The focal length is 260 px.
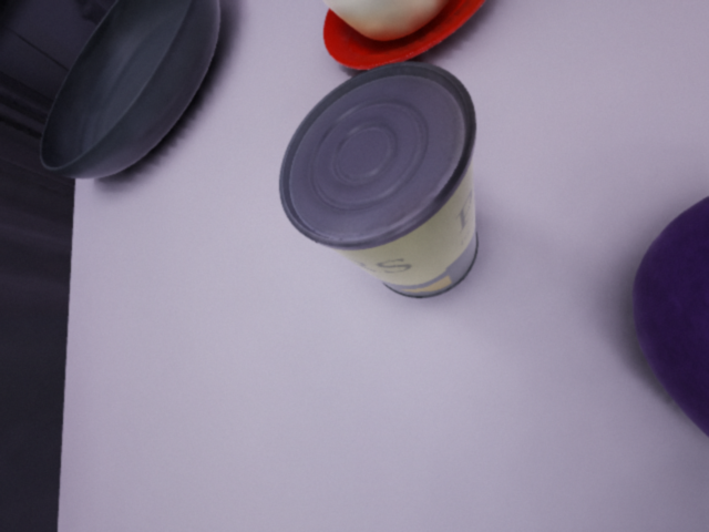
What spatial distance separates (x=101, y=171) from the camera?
0.739ft

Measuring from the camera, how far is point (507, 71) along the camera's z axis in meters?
0.113

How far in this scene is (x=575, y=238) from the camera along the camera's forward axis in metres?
0.087

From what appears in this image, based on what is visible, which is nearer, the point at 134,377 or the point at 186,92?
the point at 134,377

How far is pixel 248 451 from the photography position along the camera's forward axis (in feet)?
0.382

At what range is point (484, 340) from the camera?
3.53 inches

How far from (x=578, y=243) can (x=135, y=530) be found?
0.235 meters

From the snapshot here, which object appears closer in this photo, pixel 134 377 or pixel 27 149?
pixel 134 377

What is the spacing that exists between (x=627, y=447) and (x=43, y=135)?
1.604ft

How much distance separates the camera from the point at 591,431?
0.073 metres

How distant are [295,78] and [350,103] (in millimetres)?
154

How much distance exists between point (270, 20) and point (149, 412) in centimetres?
29.8

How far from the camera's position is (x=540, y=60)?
4.28 inches

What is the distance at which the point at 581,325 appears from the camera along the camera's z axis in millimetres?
80

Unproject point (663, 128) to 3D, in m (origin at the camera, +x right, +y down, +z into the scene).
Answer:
(0.100, -0.045, 0.085)

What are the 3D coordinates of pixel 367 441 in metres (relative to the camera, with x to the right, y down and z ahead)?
(0.005, 0.065, 0.097)
